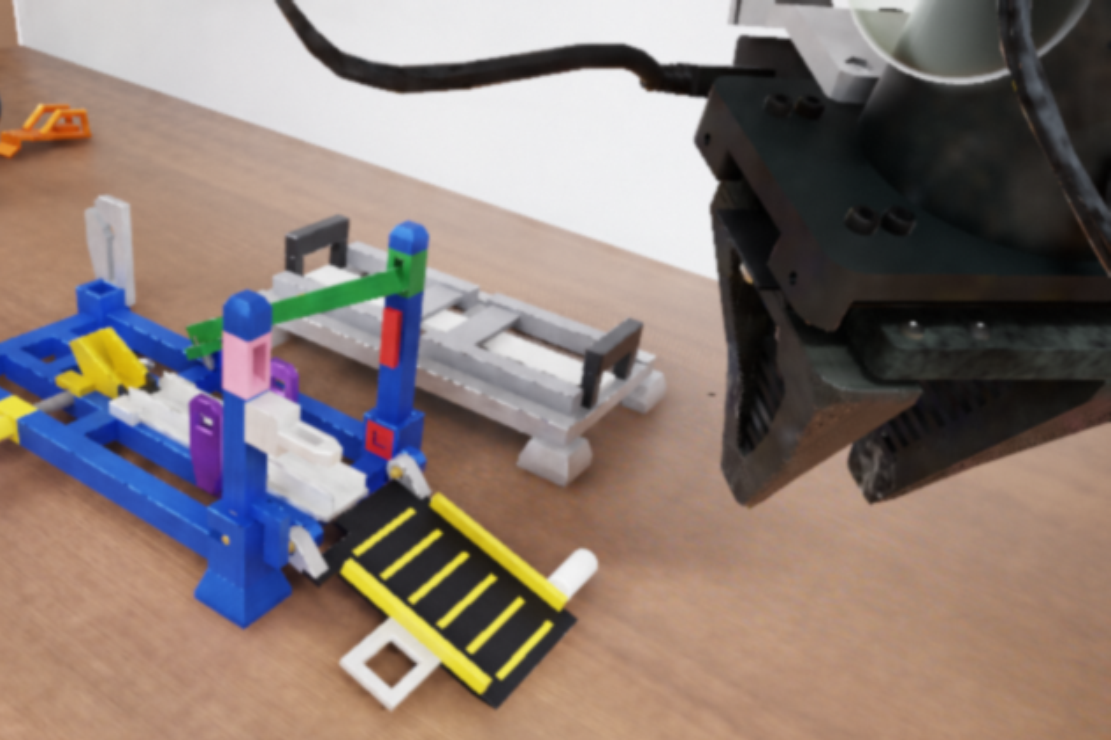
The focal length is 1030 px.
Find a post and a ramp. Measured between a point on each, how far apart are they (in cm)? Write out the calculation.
Post: at (273, 422), depth ≈ 35.7 cm
Ramp: at (503, 630), depth ≈ 40.9 cm
Gap in the image plane ≈ 11.8 cm
Depth gap = 40.9 - 35.7 = 5.2 cm
Total distance = sqrt(gap in the image plane^2 + depth gap^2) = sqrt(11.8^2 + 5.2^2) = 12.9 cm
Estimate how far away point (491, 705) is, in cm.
38.1
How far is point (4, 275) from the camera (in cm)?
65.1
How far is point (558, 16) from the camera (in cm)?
75.9
